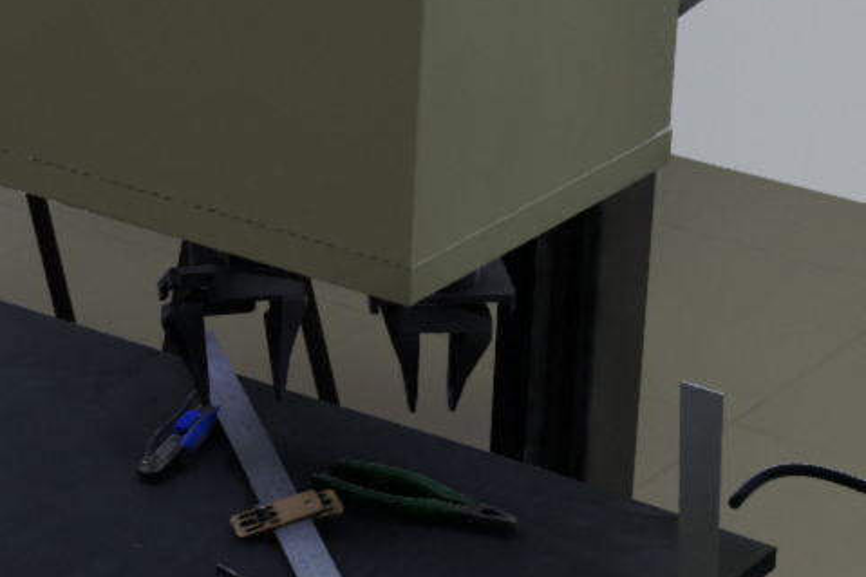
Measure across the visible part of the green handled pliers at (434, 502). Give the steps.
Actual size: about 16.0 cm
Endpoints: (317, 473), (516, 523)
Size in the image = sqrt((516 - 317)^2 + (523 - 473)^2) = 205 px
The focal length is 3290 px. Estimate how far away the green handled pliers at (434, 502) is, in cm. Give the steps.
Depth = focal length * actual size / size in the image = 3290 * 16.0 / 205 = 256.8 cm
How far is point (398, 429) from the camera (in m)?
2.56
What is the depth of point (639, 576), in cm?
234.8
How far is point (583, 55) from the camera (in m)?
1.64
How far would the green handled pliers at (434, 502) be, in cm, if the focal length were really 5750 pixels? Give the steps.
Depth = focal length * actual size / size in the image = 5750 * 16.0 / 205 = 448.8 cm
